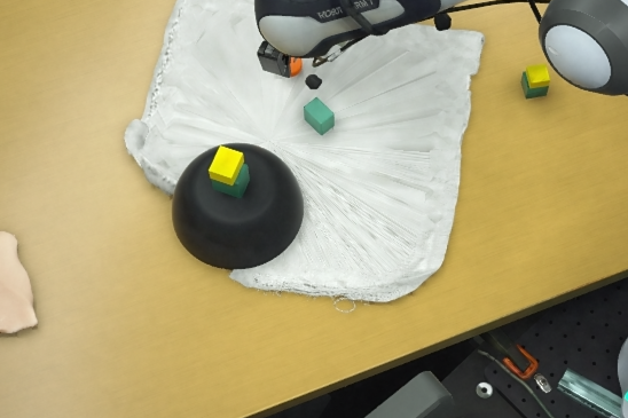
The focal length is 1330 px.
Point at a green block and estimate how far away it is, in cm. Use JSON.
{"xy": [242, 180], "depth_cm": 159.7}
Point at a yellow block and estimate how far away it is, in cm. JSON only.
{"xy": [225, 160], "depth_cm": 157.7}
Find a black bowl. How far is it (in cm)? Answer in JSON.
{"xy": [196, 207], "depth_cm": 162.2}
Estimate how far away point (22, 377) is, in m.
1.592
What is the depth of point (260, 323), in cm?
162.7
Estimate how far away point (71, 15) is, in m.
1.835
